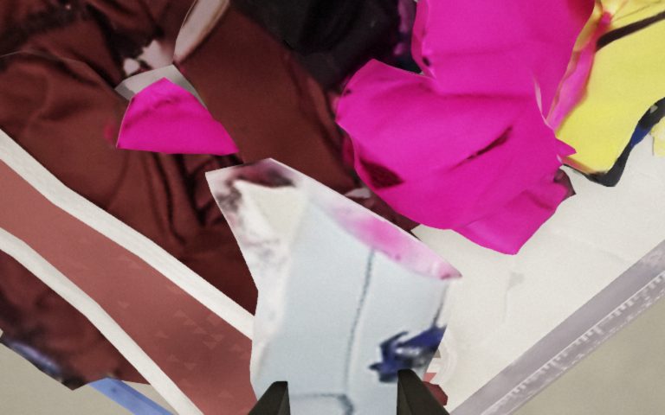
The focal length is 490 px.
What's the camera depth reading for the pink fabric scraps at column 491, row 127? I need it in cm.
It's about 15.3 cm away.

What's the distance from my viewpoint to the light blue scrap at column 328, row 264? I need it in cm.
Roughly 9.4 cm from the viewpoint.

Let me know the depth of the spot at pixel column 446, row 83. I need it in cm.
It's about 15.2 cm away.

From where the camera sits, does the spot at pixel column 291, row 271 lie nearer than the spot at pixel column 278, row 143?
yes

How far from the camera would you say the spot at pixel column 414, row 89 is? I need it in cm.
It's about 15.7 cm away.

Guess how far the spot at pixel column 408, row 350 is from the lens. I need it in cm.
Estimated at 10.2 cm.

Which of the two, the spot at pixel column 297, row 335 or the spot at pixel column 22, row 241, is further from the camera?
The spot at pixel column 22, row 241 is the more distant one.

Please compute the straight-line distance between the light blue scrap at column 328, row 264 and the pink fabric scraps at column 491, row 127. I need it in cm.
They're about 8.5 cm apart.

